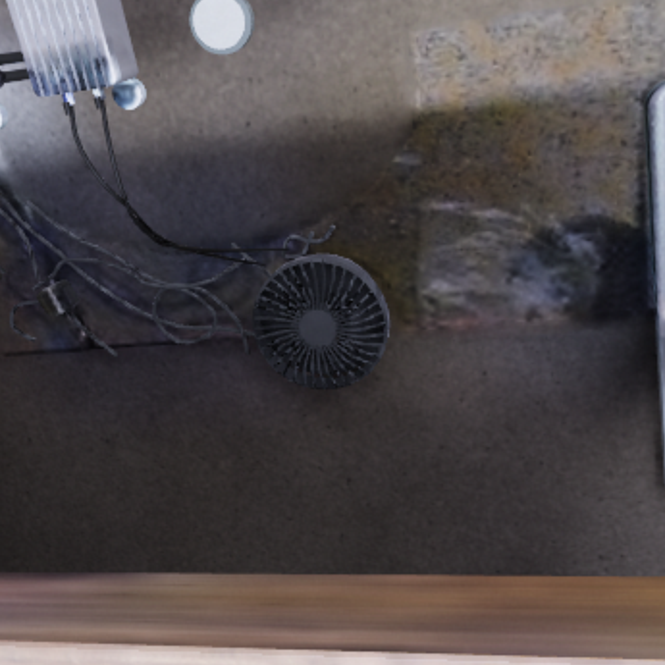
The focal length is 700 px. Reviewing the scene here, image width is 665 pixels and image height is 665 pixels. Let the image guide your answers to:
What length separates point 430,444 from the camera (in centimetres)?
122.0

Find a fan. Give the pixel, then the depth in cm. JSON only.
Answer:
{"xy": [301, 309], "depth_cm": 103.9}

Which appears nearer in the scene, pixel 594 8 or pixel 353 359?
pixel 594 8

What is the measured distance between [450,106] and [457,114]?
1.6cm

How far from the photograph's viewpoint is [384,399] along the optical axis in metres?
1.192

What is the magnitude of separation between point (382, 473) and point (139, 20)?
2.752 feet

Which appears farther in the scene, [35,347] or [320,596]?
[35,347]

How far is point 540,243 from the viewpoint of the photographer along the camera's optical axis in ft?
3.353

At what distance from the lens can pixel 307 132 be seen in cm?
99.1

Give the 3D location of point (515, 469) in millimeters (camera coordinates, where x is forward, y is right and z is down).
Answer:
(1218, 305, 220)

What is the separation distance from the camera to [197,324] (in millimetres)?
1178

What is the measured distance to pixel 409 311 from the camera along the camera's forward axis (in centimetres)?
110.7

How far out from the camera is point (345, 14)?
2.964 ft

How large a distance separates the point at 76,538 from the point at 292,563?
1.426 ft

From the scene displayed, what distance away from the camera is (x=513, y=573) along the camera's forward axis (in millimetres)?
1324

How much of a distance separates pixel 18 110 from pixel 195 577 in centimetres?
103.2

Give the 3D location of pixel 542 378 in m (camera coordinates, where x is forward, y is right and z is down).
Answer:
(1.129, 0.331, 0.067)
